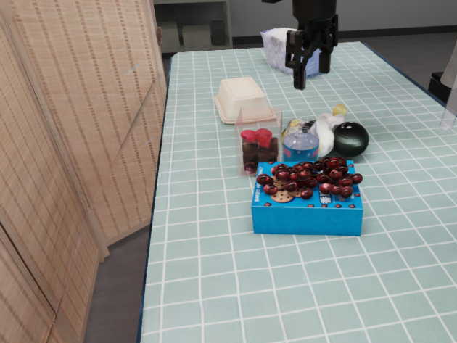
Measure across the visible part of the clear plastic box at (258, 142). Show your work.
Actual span ≈ 8.5 cm
Edges: (235, 142), (282, 142)
Span in pixels = 282 − 235 = 47 px
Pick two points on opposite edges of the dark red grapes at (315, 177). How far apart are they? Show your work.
Actual span ≈ 16.1 cm
Edges: (256, 180), (362, 176)
Span in pixels = √((362 − 256)² + (180 − 176)²) = 106 px
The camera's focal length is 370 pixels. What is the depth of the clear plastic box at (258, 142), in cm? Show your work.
Depth = focal length × actual span ÷ span in pixels = 370 × 8.5 ÷ 47 = 66.9 cm
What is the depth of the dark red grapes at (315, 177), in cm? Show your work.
Depth = focal length × actual span ÷ span in pixels = 370 × 16.1 ÷ 106 = 56.2 cm
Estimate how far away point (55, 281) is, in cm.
109.5
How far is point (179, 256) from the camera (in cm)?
53.8
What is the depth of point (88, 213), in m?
1.45
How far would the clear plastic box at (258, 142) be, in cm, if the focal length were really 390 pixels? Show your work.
Depth = focal length × actual span ÷ span in pixels = 390 × 8.5 ÷ 47 = 70.5 cm
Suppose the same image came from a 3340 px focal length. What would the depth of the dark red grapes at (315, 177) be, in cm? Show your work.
Depth = focal length × actual span ÷ span in pixels = 3340 × 16.1 ÷ 106 = 507.3 cm
